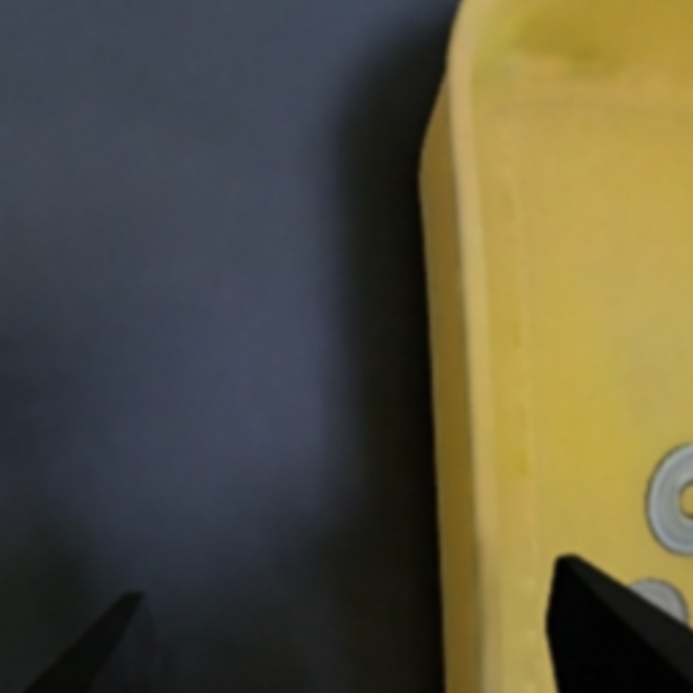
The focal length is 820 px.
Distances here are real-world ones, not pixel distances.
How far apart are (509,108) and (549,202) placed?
0.028 m

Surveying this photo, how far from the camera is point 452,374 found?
16.4 centimetres

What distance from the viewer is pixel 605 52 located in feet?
0.675

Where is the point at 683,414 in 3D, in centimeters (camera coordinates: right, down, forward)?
(9.4, 1.8, 21.6)

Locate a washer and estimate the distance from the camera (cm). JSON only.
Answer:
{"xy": [680, 538], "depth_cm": 21.2}

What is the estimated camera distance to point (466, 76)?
14.0cm

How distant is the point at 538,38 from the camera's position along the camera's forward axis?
0.651ft

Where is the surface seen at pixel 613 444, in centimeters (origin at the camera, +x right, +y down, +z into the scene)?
(7.2, 2.6, 21.1)

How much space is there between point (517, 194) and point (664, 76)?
0.061 metres

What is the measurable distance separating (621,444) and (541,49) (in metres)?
0.107

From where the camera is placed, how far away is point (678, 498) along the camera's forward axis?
0.697 feet

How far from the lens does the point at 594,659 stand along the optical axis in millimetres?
91

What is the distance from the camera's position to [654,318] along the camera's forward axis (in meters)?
0.216

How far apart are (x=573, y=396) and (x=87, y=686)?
6.27 inches

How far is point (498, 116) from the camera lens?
0.211 metres
